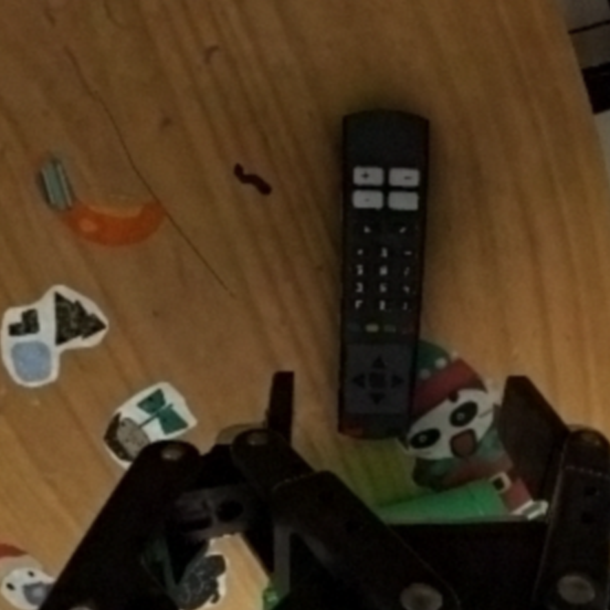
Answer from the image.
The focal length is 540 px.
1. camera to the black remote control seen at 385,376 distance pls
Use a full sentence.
The distance from the camera to the black remote control seen at 385,376 is 25.0 cm.
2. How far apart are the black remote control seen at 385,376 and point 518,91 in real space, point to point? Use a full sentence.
Taking depth into account, the black remote control seen at 385,376 and point 518,91 are 14.8 cm apart.
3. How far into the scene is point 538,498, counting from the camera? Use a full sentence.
The photo places point 538,498 at a depth of 12.6 cm.
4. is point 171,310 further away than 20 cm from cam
Yep
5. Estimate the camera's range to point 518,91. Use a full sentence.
From the lens, point 518,91 is about 22.4 cm away.
